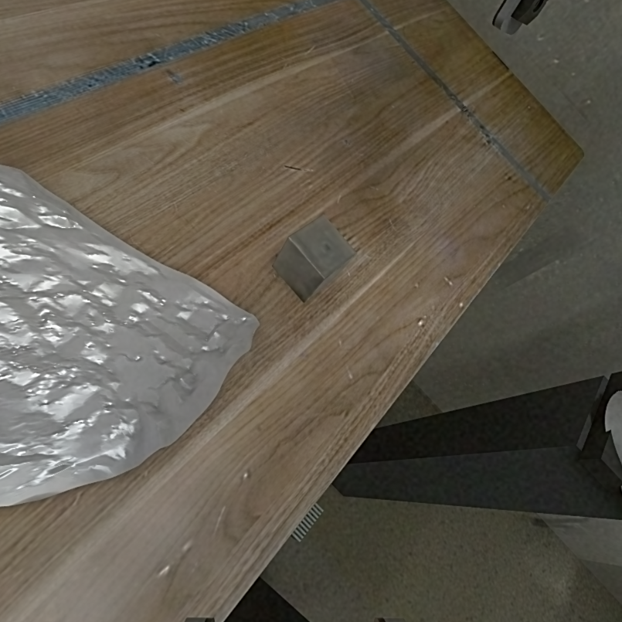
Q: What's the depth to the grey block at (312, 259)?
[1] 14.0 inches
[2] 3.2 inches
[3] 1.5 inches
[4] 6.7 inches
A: 1
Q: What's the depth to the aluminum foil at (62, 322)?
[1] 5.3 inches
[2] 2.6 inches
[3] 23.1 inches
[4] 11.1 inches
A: 4
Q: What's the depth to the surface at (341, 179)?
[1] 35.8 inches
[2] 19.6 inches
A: 2
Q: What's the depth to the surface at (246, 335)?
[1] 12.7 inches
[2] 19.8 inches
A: 1
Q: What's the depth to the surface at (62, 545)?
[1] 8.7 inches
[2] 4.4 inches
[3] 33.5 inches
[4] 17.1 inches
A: 1
